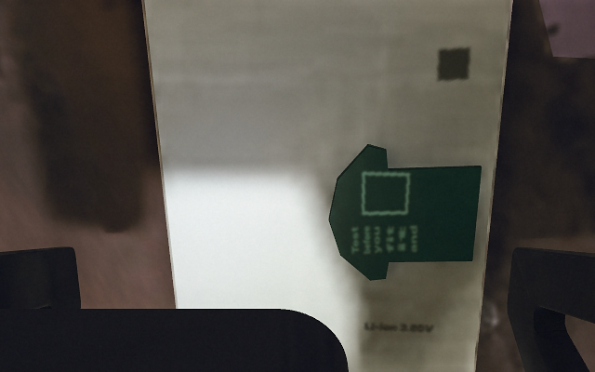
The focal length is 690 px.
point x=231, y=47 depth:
13 cm
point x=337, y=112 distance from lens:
14 cm
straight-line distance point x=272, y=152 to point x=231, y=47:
2 cm
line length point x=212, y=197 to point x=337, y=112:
3 cm
